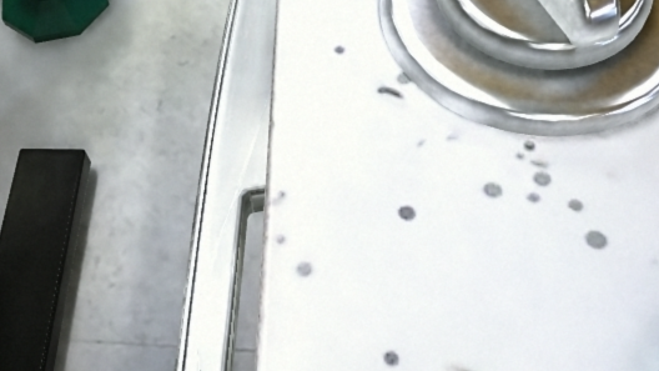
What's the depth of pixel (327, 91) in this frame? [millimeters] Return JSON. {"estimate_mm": 139}
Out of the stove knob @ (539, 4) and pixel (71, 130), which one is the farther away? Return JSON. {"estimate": "pixel (71, 130)"}
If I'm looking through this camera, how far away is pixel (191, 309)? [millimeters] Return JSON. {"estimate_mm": 255}
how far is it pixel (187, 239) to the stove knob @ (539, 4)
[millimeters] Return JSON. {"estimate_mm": 634}
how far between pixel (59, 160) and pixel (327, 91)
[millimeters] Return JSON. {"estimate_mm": 650}
